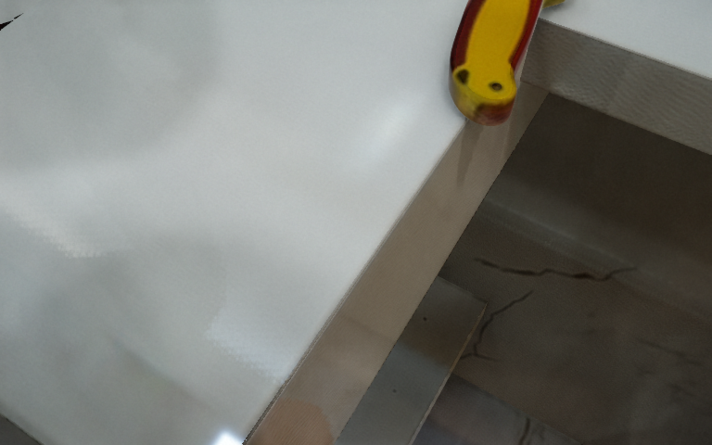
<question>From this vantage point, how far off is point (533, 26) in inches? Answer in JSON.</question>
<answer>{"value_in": 12.9}</answer>
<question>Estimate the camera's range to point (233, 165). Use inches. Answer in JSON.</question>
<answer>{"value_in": 11.8}</answer>
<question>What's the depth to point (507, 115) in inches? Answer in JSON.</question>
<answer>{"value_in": 12.0}</answer>
